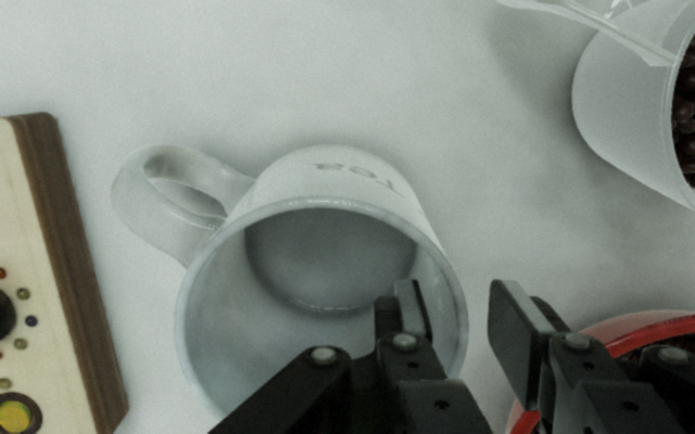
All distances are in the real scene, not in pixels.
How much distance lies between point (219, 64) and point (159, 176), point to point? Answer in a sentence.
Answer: The distance of point (219, 64) from point (159, 176) is about 5.5 cm.
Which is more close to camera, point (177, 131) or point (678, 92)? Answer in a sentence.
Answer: When point (177, 131) and point (678, 92) are compared by distance to the camera, the closer is point (678, 92).
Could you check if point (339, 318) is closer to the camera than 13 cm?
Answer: No.
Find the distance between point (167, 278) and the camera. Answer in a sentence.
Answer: Point (167, 278) lies at roughly 24.9 cm from the camera.
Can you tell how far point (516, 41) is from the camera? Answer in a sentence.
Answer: From the viewpoint of this photo, point (516, 41) is 22.1 cm away.
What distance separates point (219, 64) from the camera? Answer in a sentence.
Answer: The depth of point (219, 64) is 22.4 cm.
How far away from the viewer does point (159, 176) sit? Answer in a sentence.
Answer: The distance between the camera and point (159, 176) comes out to 20.4 cm.
